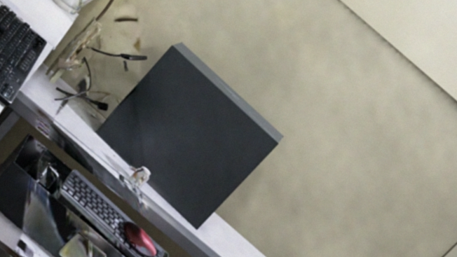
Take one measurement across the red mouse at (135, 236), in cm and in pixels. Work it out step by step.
Physical span ≈ 10.1 cm
Opposite edges: (123, 224), (154, 255)
Span in the image = √((154 − 123)² + (255 − 224)²) = 44 px
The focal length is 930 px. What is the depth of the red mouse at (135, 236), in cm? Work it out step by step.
Distance from the camera = focal length × physical span / span in the image = 930 × 10.1 / 44 = 213.5 cm
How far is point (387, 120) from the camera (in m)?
2.471
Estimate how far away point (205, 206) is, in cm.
235.1
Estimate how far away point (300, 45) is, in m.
2.475
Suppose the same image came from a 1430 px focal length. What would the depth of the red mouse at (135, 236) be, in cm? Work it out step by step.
Distance from the camera = focal length × physical span / span in the image = 1430 × 10.1 / 44 = 328.2 cm
